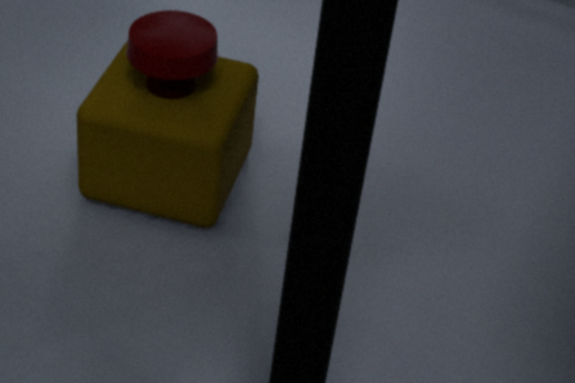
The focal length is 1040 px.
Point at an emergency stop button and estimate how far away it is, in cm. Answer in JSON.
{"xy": [187, 107], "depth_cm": 47.2}
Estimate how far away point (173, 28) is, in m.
0.467
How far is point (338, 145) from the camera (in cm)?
26.6
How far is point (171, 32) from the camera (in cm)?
46.5
